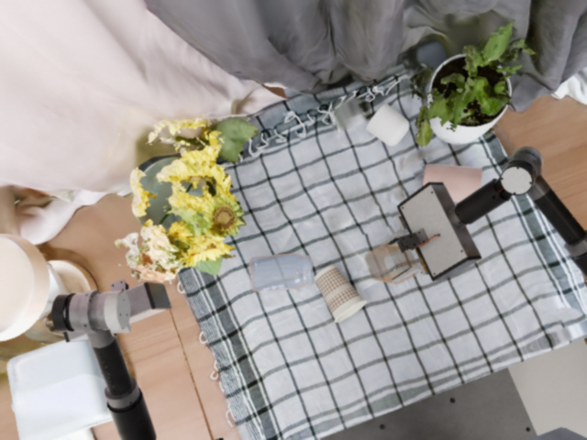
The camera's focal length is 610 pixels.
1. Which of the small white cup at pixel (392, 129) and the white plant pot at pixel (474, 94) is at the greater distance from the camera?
the small white cup
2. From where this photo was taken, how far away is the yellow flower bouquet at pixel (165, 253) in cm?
104 cm
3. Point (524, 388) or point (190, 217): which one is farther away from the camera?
point (524, 388)
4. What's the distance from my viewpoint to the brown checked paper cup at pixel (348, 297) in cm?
117 cm
